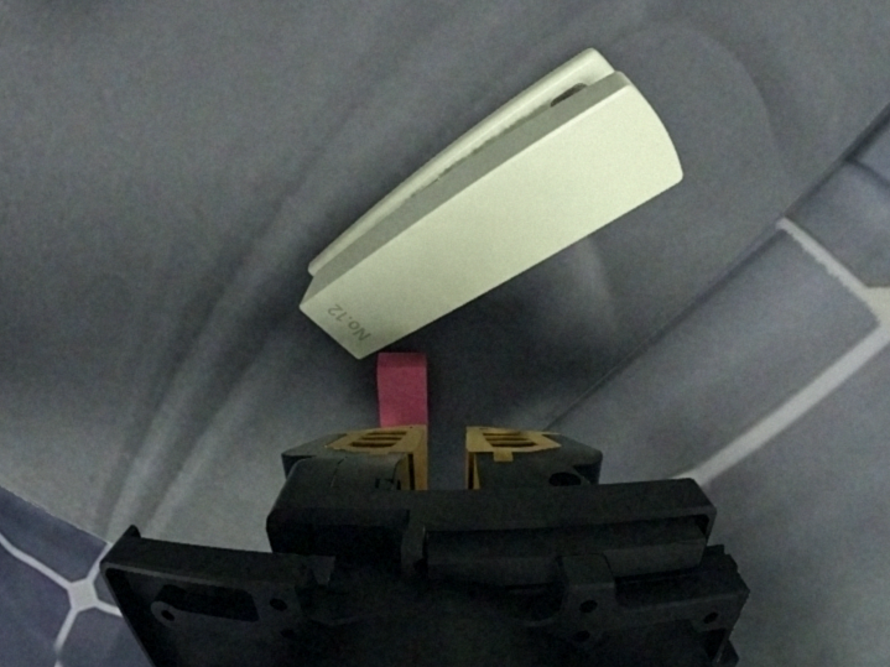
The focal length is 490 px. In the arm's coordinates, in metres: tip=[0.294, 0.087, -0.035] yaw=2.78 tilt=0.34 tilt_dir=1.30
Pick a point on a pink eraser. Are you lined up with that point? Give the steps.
Pink eraser: at (410, 374)
Where the gripper would land: (444, 358)
Offset right in the image ≈ -0.014 m
Offset up in the image ≈ 0.000 m
Image right, in the arm's axes = (cos(yaw), sin(yaw)) = (cos(2.78), sin(2.78)) = (-0.935, 0.354)
Image up, in the arm's axes = (-sin(yaw), cos(yaw)) = (-0.354, -0.935)
Move = offset right * image right + offset up * image up = -0.014 * (-0.935, 0.354) + 0.000 * (-0.354, -0.935) = (0.013, -0.005) m
Goal = tip + move = (0.294, 0.087) + (0.013, -0.005) = (0.307, 0.082) m
Distance to move = sqrt(0.013^2 + (-0.005)^2) = 0.014 m
Lined up (within 0.02 m)? 0.014 < 0.02, so yes
